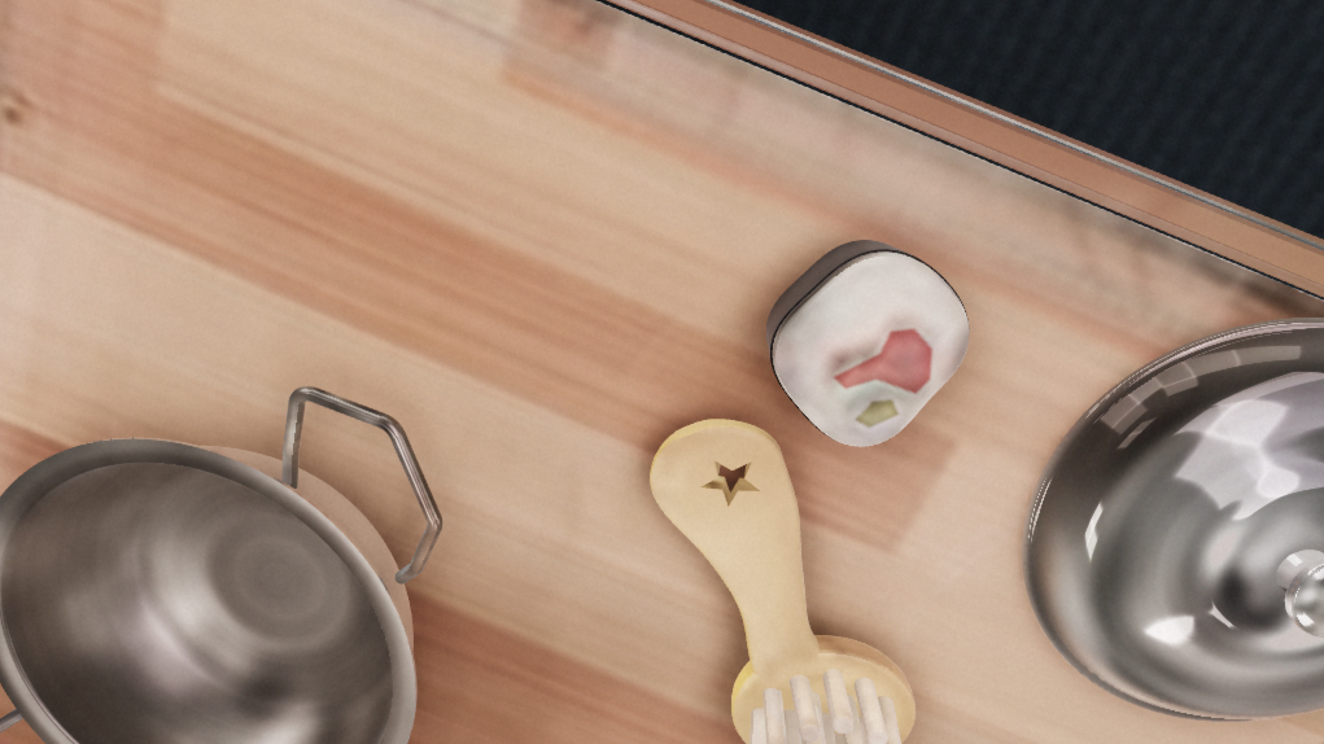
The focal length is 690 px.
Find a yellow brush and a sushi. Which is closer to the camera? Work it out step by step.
Yellow brush: pixel (785, 695), depth ≈ 15.1 cm
Sushi: pixel (887, 303), depth ≈ 11.6 cm
Comparison: 11.6 < 15.1
Answer: sushi
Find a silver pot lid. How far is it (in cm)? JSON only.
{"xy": [1296, 455], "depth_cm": 12.6}
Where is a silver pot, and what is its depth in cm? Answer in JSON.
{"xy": [99, 613], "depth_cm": 16.3}
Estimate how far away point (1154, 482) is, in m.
0.132
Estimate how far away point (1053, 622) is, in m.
0.150
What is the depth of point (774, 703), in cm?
14.7
